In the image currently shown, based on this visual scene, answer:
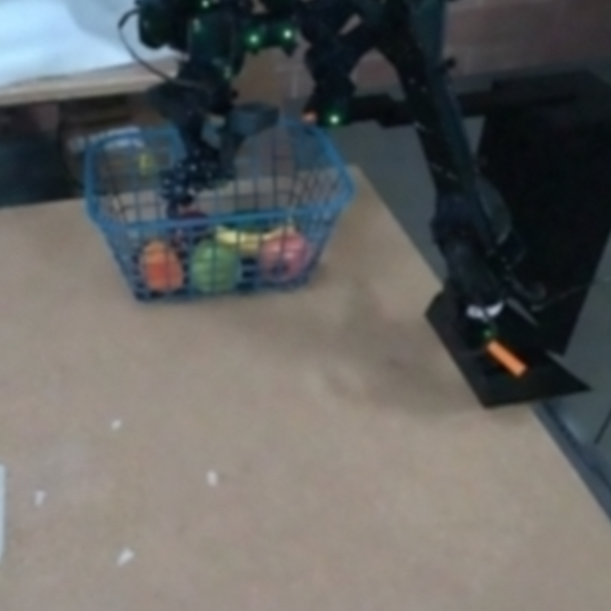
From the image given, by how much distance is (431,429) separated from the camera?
906 mm

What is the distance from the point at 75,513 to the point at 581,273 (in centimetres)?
130.3

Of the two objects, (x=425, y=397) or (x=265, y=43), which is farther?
(x=265, y=43)

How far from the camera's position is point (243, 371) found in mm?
952

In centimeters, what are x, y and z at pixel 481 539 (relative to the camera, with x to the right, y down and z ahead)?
(17.4, 23.5, 80.3)

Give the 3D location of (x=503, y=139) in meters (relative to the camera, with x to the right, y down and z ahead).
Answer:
(0.403, -0.347, 1.584)

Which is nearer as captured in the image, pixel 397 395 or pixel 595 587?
pixel 595 587

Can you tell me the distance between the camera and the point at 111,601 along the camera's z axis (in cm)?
71.3

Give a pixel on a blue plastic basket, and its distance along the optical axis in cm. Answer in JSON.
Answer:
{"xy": [165, 225], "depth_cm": 88.6}

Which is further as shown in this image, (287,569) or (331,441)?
(331,441)

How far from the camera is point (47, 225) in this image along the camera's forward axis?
1162mm

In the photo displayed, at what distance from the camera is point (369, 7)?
0.71m

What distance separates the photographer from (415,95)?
0.77 meters

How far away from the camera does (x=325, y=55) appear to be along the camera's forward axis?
1234 mm

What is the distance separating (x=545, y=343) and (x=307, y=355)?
1.04 meters

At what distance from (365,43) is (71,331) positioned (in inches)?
27.27

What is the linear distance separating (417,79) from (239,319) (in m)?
0.42

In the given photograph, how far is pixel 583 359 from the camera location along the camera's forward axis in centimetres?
240.1
